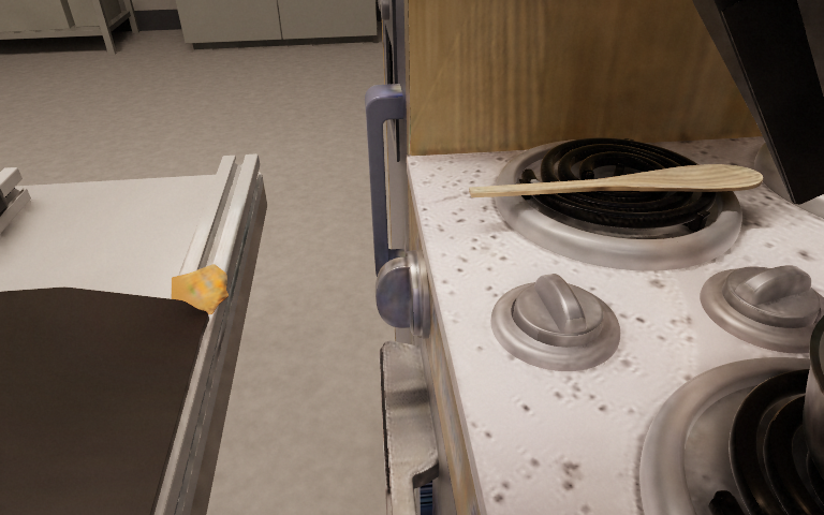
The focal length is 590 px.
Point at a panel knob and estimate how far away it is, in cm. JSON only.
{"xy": [398, 279], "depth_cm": 35.0}
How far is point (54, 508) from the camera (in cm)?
15.0
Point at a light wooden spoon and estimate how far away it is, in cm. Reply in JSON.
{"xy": [695, 182], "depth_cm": 31.4}
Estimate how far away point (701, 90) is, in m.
0.389
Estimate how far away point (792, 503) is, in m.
0.165
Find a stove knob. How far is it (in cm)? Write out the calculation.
Location: (773, 287)
Endpoints: (771, 268), (771, 325)
Span in the image = 325 - 268 = 57 px
True span ≈ 2.4 cm
Distance = focal length * true span / span in the image = 590 * 2.4 / 57 = 24.8 cm
